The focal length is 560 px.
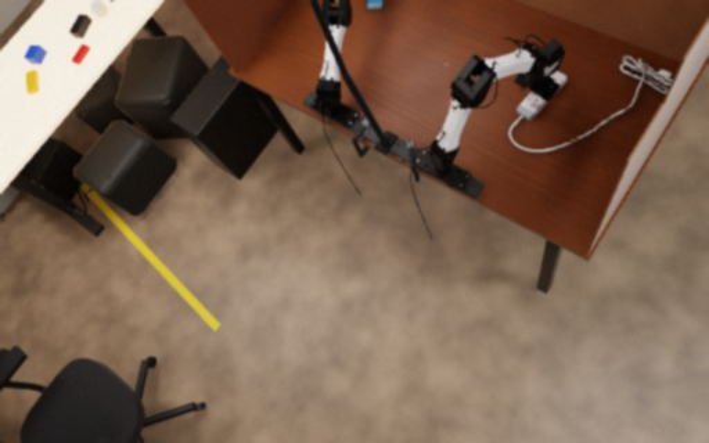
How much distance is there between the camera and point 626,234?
8.170ft

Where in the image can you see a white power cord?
[662, 75]

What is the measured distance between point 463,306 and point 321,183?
98.7cm

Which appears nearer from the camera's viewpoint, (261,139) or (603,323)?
(603,323)

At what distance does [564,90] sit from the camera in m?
2.004

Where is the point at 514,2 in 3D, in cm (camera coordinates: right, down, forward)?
(63.0, -86.4, 219.4)

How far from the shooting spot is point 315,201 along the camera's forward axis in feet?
9.641

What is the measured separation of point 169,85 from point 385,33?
1.278 meters

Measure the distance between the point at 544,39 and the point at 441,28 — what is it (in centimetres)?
40.4

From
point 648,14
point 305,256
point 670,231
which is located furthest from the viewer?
point 305,256

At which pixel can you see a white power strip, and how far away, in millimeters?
[535,104], 1981 millimeters

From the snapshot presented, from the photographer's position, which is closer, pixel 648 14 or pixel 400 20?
pixel 648 14

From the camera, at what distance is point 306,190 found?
2.975 m

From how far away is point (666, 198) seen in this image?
250.4cm

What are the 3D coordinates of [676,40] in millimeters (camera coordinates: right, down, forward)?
(1079, -606, 1868)

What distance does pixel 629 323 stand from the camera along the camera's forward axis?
235.7cm

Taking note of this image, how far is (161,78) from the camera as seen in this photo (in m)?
2.952

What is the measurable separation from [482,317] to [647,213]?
873mm

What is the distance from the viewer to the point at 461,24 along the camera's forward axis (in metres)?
2.217
